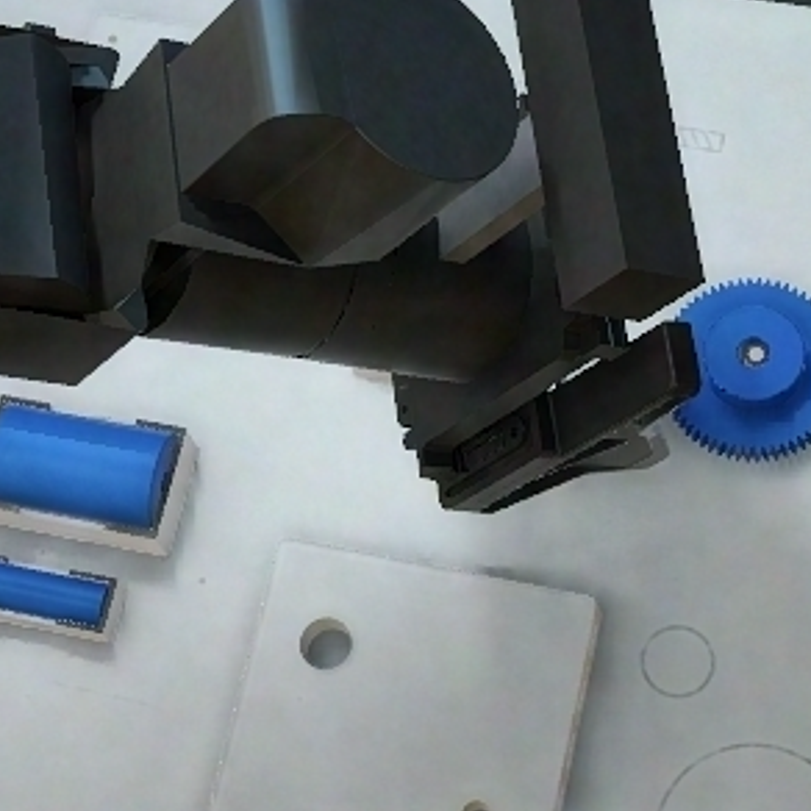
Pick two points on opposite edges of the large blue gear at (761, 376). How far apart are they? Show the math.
Real span ≈ 6.1 cm
Opposite edges: (759, 460), (764, 283)
Span in the image = √((764 - 759)² + (460 - 283)²) = 177 px
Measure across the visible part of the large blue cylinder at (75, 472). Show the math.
Real span ≈ 3.3 cm
Opposite edges: (68, 516), (86, 417)
Span in the image = √((86 - 68)² + (516 - 417)²) = 101 px
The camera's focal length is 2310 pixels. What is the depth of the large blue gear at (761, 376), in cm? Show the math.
Distance from the camera = focal length × real span / span in the image = 2310 × 6.1 / 177 = 79.6 cm
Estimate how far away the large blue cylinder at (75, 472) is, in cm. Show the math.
Distance from the camera = focal length × real span / span in the image = 2310 × 3.3 / 101 = 75.5 cm
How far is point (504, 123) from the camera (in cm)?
55.1
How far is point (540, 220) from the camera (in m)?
0.631
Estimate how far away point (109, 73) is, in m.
0.586
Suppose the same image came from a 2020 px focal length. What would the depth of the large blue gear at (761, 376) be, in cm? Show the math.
Distance from the camera = focal length × real span / span in the image = 2020 × 6.1 / 177 = 69.6 cm
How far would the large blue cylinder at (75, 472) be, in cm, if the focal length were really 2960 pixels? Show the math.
Distance from the camera = focal length × real span / span in the image = 2960 × 3.3 / 101 = 96.7 cm
